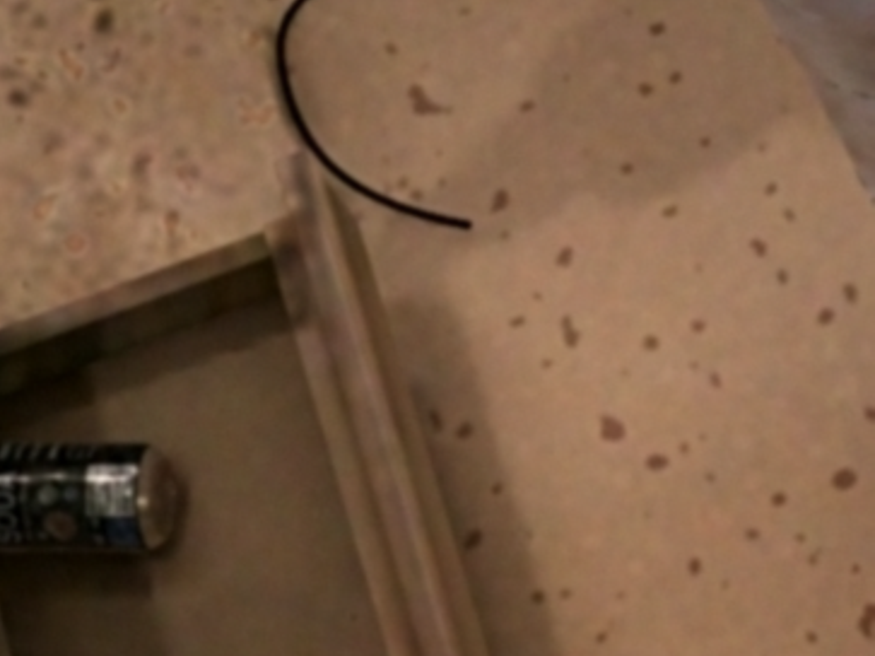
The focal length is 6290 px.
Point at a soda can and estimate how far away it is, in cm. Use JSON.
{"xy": [30, 502], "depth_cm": 379.6}
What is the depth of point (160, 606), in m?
3.819
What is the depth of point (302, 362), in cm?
375.7
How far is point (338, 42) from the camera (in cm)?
402.6
